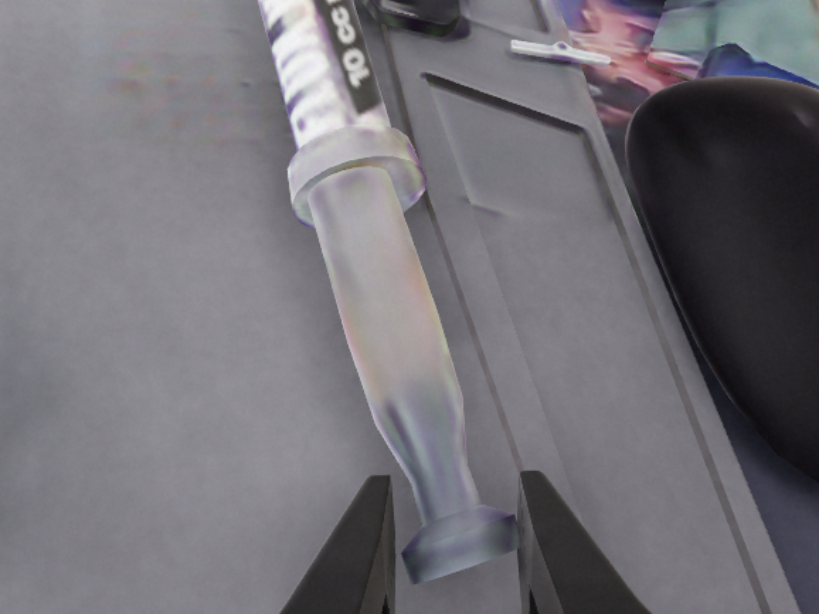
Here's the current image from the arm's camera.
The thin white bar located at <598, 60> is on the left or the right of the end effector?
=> Right, no doubt.
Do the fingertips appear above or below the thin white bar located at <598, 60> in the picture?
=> In the picture, the fingertips are below the thin white bar located at <598, 60>.
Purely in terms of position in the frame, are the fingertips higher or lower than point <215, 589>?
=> In the frame, the fingertips appear higher than point <215, 589>.
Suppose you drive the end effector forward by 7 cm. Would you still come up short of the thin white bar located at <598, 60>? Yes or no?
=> yes
